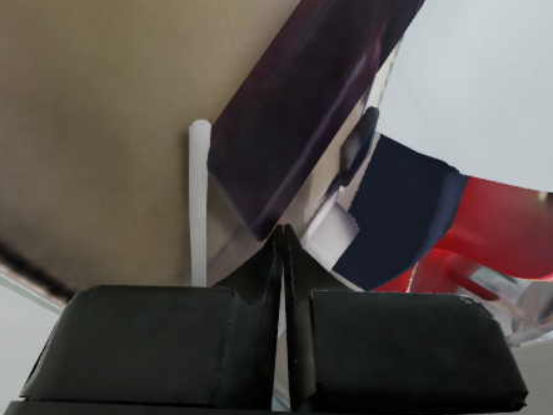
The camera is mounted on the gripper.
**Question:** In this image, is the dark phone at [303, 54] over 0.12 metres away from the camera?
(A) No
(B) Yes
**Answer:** A

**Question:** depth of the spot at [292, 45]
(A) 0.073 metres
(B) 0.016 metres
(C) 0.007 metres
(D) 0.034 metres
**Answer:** A

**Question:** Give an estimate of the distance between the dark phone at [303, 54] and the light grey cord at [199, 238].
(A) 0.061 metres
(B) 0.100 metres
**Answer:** A

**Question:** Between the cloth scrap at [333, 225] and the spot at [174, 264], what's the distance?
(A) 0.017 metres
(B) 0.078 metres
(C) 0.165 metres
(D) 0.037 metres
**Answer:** C

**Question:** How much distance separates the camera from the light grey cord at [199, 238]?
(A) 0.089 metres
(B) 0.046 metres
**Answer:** A

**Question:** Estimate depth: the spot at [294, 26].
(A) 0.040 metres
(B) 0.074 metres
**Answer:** B

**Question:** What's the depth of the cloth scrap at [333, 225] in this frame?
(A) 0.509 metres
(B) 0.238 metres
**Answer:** B

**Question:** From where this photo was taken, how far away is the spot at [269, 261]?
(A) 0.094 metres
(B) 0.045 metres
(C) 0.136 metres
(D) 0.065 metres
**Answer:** A

